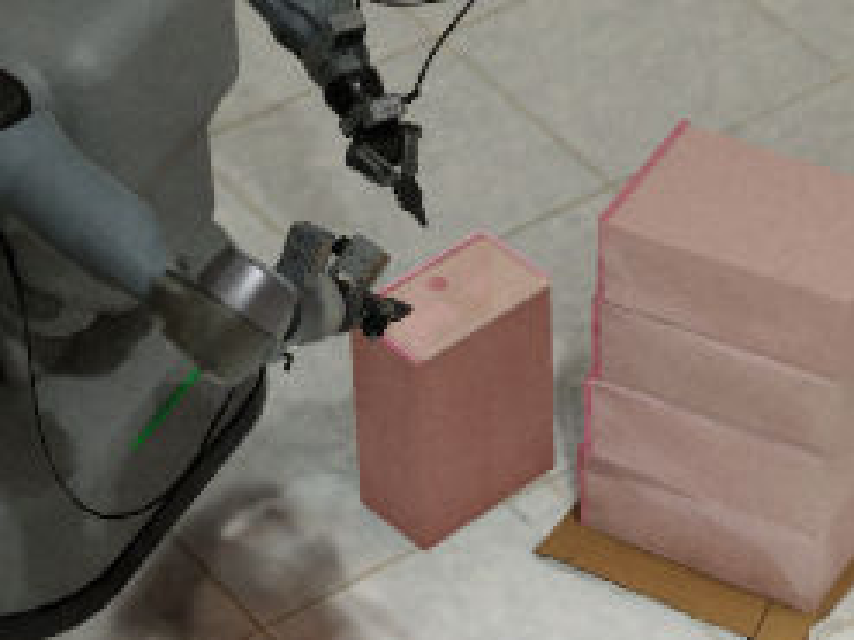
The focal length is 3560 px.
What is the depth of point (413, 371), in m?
3.901
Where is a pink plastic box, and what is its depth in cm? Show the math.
Position in the image: (440, 437)
Edge pixels: (449, 249), (455, 532)
Span in the image = sqrt((455 - 449)**2 + (532 - 249)**2) = 283 px
Real span ~ 33.4 cm
Distance = focal length * real span / span in the image = 3560 * 33.4 / 283 = 420.2 cm
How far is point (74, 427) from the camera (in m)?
3.813
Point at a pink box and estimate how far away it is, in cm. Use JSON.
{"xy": [779, 261], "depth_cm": 377.1}
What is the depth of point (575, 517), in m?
4.127
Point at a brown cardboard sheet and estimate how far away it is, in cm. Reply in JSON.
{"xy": [762, 624], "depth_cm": 402.1}
